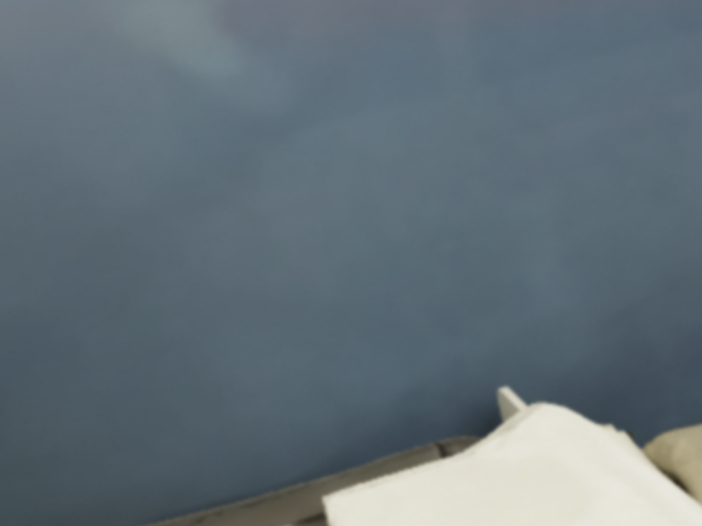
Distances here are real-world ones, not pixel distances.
**Question:** How far does pixel [492, 321] sit from pixel [576, 522]? A rough figure will do.
**Answer:** 0.7 m

**Question:** How far does pixel [260, 137] sit from pixel [645, 143]? A rough figure will do.
**Answer:** 0.8 m

**Question:** How far does pixel [188, 217] sit from pixel [411, 47]? A rough figure will do.
**Answer:** 0.6 m

**Question:** depth check: pixel [576, 522] vs pixel [645, 143], which is farther
**Answer:** pixel [645, 143]

**Question:** How much distance separates the camera from pixel [492, 321]? A rough figure will do.
**Answer:** 2.2 m

**Question:** How far does the camera sit from pixel [411, 47]? A rough figure will do.
**Answer:** 2.0 m

**Question:** depth of pixel [260, 137]
A rough figure will do.
**Answer:** 2.0 m

